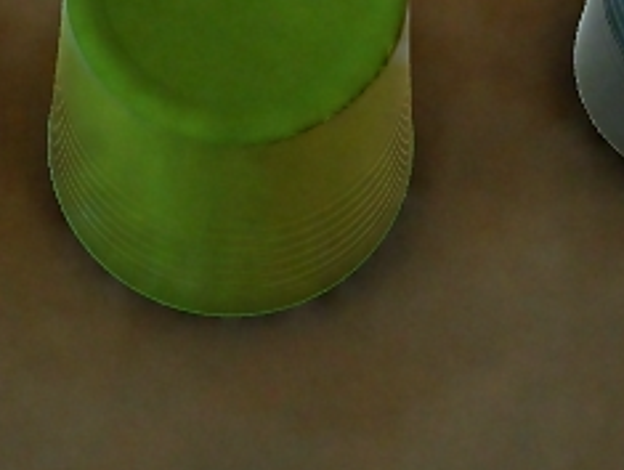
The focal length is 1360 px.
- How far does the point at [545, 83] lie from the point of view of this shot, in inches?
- Around 11.5 in
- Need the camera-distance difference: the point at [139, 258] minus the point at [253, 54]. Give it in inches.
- Around 2.2 in
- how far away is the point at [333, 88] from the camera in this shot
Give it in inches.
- Around 7.8 in
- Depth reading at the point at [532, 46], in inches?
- Around 11.6 in
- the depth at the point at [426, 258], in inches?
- Around 11.1 in
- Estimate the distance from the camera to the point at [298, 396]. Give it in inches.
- Around 10.8 in
